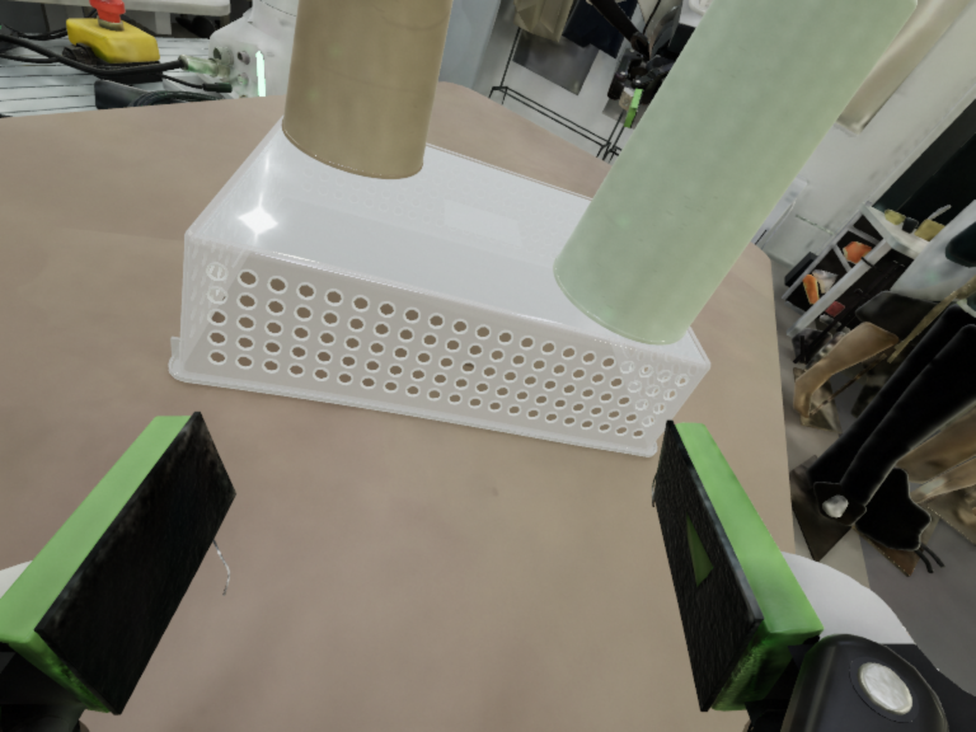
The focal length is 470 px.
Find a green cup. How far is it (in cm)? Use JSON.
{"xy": [643, 249], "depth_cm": 22.2}
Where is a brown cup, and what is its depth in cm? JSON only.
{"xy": [375, 83], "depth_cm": 24.4}
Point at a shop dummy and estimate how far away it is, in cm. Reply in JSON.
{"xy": [927, 395], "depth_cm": 141.5}
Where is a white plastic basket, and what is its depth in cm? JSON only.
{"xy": [470, 245], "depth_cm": 26.6}
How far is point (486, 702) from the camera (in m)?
0.18
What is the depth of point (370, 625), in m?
0.18
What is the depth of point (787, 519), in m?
0.31
